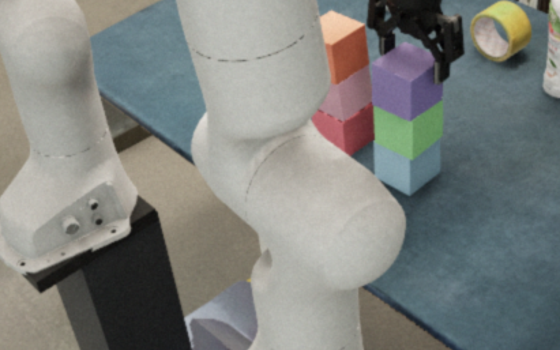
**Question:** the camera and the green cube at (425, 134) less than 9.1 ft apart?
**Answer:** Yep

**Question:** Depth reading at the yellow tape roll at (499, 49)?
**Answer:** 5.4 ft

**Question:** I'd like the distance from the camera to the purple cube at (397, 81).
**Answer:** 4.2 ft

